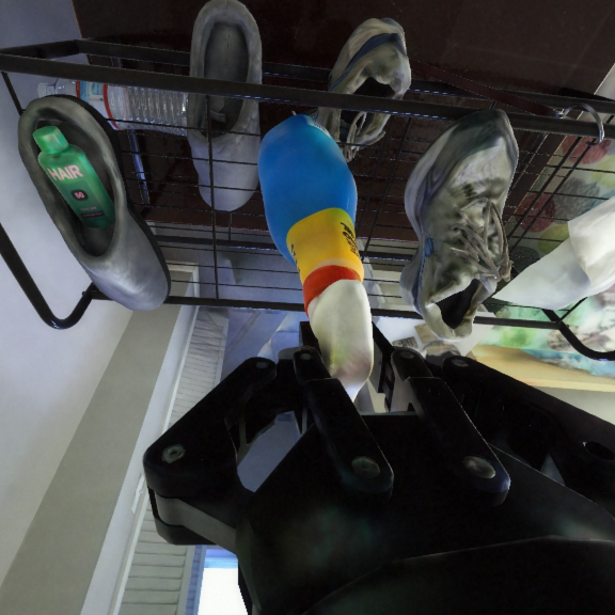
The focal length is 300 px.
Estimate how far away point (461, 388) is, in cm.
11.4
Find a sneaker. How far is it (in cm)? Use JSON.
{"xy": [486, 145], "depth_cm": 28.0}
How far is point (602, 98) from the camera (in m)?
0.48
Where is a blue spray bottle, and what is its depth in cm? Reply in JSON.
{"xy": [318, 230], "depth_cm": 19.9}
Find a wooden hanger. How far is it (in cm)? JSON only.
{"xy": [522, 106], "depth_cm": 36.8}
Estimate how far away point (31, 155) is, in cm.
28.9
